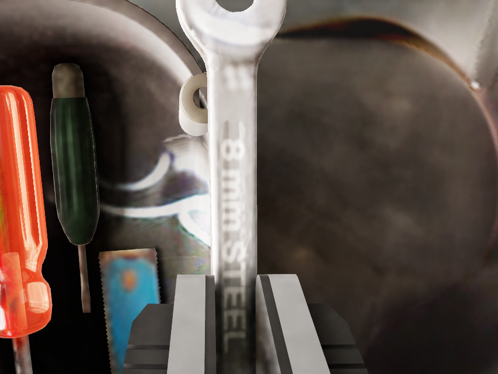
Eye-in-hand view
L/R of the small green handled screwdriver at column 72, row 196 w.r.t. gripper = left
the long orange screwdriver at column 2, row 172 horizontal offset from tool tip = 7.4 cm to the left
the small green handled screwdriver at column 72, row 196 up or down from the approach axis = down
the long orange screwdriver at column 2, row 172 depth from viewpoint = 17.3 cm
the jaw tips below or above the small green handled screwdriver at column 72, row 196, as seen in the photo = below
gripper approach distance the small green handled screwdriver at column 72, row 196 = 9.9 cm
